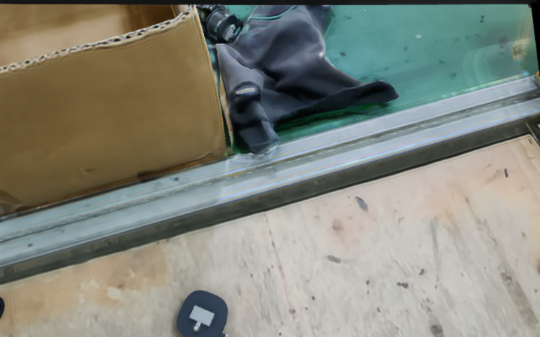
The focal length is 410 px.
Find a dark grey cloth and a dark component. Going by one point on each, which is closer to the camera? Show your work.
Dark grey cloth: at (275, 48), depth: about 40.9 cm
Dark component: at (197, 312), depth: about 29.9 cm
Compare the depths: 29.9 < 40.9
Closer to the camera: dark component
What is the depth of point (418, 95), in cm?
42.4
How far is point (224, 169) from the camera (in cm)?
36.0
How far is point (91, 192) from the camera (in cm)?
35.5
